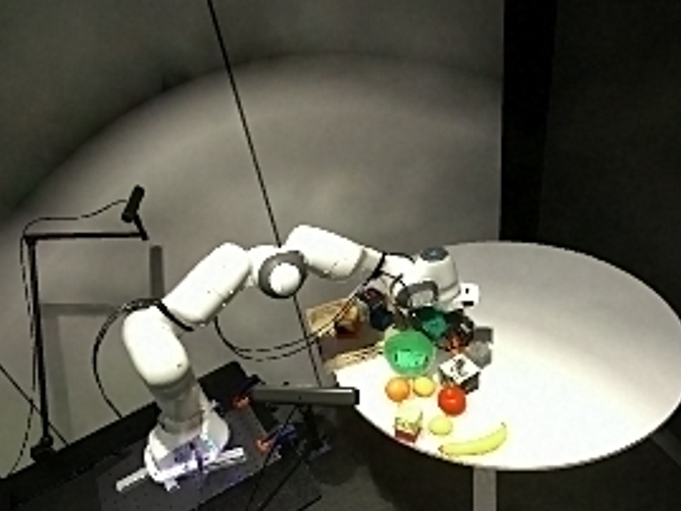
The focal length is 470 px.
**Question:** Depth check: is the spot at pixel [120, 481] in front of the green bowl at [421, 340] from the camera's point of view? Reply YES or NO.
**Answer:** YES

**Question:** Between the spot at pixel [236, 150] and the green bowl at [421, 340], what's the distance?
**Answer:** 0.91 m

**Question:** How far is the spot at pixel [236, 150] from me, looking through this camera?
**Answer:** 1.70 m

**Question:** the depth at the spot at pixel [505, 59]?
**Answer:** 1.90 m

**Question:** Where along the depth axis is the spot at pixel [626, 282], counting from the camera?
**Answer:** 1.61 m

